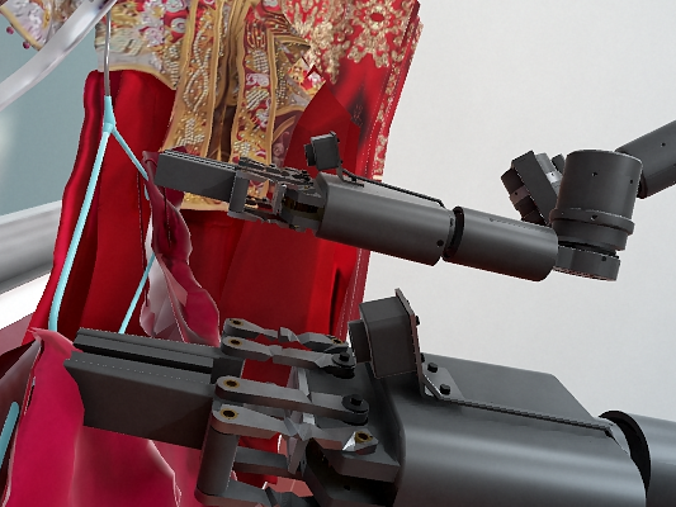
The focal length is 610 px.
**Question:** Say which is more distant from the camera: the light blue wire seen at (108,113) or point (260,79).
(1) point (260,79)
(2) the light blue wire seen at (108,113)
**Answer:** (1)

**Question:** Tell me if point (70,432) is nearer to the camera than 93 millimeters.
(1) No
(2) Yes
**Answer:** (1)

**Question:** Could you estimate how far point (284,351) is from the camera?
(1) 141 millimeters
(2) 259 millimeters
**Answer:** (2)

